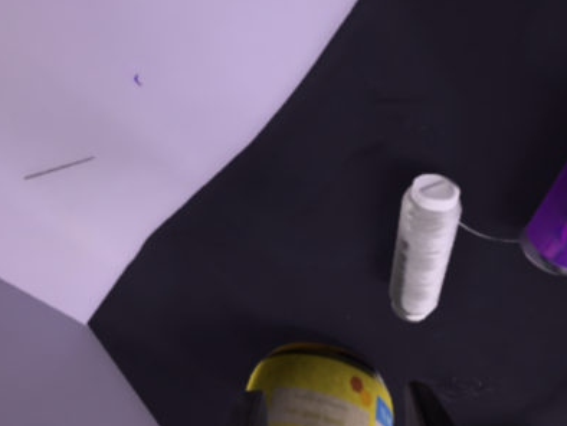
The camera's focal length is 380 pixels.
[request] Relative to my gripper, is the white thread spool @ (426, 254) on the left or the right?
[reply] right
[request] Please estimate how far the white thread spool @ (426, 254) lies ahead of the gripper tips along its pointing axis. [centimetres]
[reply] 3.7 cm
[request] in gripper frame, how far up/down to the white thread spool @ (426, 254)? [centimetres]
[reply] 1.7 cm up
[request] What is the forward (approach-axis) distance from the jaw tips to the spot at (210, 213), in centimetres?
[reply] 7.4 cm
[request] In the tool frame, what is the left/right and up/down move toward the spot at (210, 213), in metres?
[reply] 0.050 m to the left, then 0.012 m up
